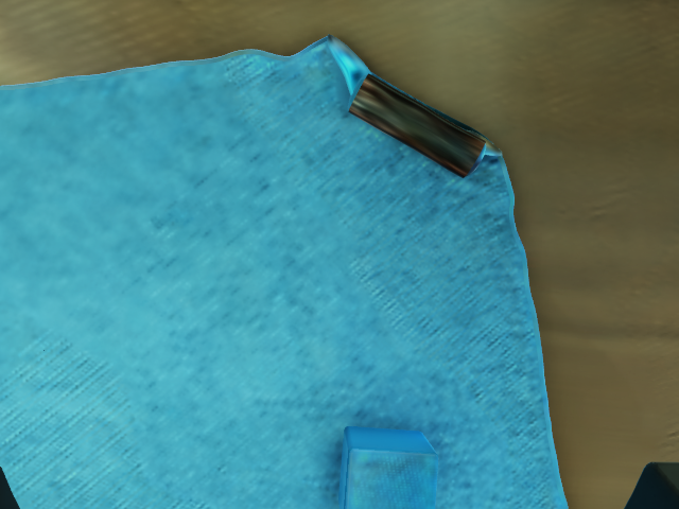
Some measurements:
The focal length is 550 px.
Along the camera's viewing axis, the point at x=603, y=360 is 0.215 m out.
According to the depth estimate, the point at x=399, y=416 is 0.209 m from the camera.
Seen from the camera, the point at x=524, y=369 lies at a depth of 0.211 m.
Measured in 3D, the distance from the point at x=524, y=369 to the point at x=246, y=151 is 0.135 m.
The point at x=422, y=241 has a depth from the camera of 0.212 m.
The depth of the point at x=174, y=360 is 0.206 m.
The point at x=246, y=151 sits 0.211 m from the camera.
